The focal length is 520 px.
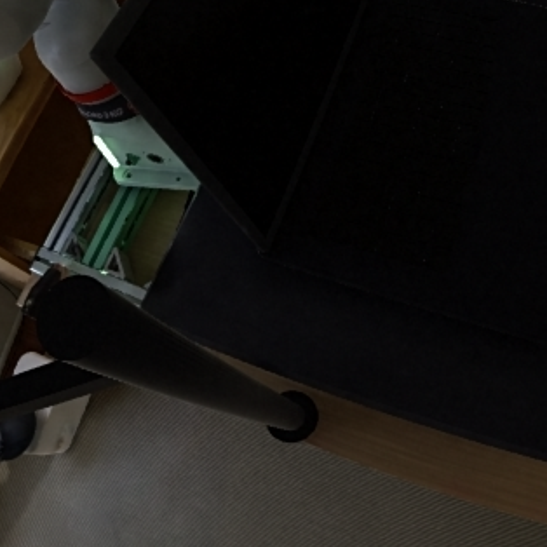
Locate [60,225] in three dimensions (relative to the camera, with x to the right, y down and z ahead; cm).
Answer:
(-30.5, -6.5, 70.3)

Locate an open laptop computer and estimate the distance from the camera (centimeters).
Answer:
[486,119], 42.9 centimeters

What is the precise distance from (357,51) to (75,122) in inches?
31.34

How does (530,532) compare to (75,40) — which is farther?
(530,532)

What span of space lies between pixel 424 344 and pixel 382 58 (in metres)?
0.274

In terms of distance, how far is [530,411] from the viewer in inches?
14.38

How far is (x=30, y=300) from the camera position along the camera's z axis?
2.022 feet

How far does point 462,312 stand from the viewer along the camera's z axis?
38.4cm

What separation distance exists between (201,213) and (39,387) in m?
0.291

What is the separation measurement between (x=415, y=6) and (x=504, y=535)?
3.789 feet

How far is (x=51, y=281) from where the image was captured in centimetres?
63.7

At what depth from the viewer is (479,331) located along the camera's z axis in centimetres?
39.5

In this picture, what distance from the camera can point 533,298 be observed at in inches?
14.62

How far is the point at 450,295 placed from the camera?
38.8cm

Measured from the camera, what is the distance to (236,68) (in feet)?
1.074

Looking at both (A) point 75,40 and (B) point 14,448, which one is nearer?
(A) point 75,40

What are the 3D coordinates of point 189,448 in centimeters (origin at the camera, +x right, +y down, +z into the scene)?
(-21.1, 46.3, 131.1)
